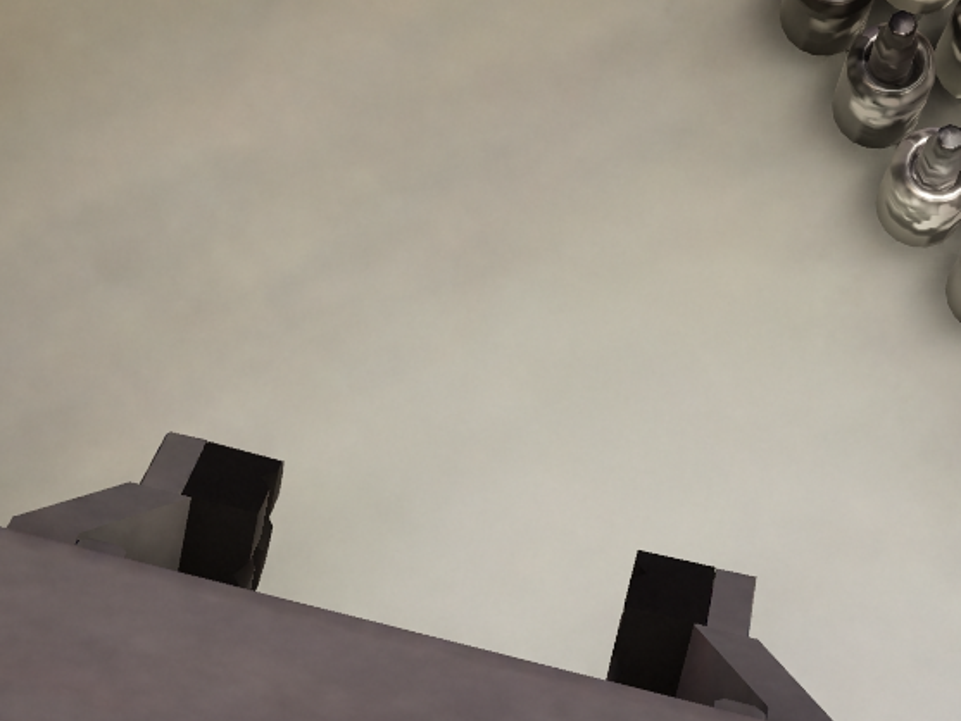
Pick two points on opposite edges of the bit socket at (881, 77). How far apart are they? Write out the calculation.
Real size ≈ 1.4 cm
Edges: (843, 65), (929, 93)
Size in the image = √((929 - 843)² + (93 - 65)²) = 90 px
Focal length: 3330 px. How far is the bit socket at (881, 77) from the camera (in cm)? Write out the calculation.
Distance = focal length × real size / size in the image = 3330 × 1.4 / 90 = 51.8 cm
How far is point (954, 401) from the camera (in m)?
0.523
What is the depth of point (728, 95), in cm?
53.8
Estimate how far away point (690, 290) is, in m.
0.530
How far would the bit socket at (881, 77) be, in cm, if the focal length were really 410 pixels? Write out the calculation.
Distance = focal length × real size / size in the image = 410 × 1.4 / 90 = 6.4 cm
